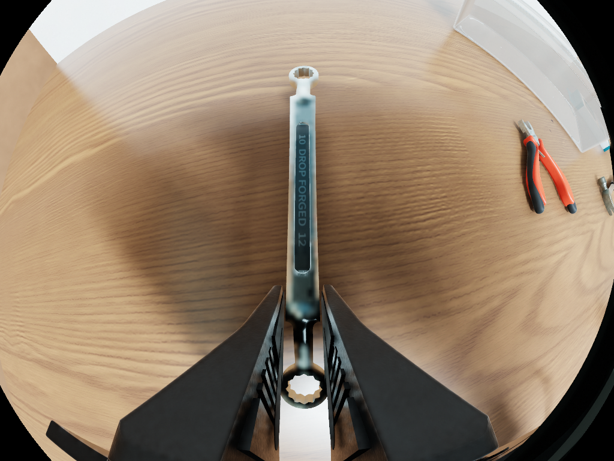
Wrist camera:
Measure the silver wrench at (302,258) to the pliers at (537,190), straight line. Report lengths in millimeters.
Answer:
around 213 mm
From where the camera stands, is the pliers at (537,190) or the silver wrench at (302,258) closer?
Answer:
the silver wrench
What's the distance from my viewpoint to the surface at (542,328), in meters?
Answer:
around 0.119 m
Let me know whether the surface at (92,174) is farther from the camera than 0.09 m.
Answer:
yes
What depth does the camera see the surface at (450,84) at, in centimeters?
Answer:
around 17.1 cm
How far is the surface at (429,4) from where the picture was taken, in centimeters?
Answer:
around 22.9 cm
